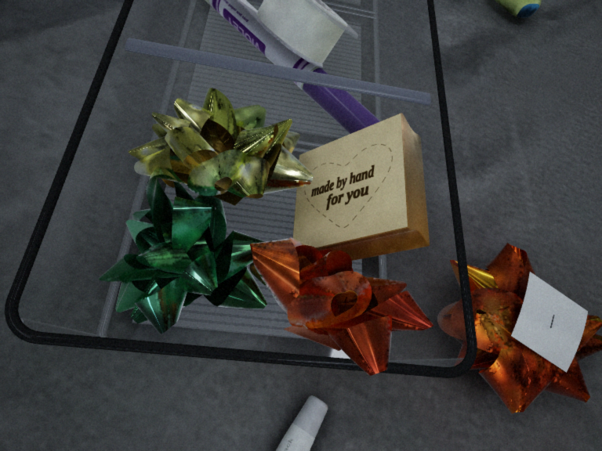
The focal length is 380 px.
1. Report the point-to-point distance between the white tape roll at (319, 21) and the white marker at (307, 420). (in cm)
17.3
2. At what distance from the camera does the white tape roll at (319, 21) appear in cm?
18.3
3. Quick one: depth of the white marker at (307, 420) in cm?
13.8
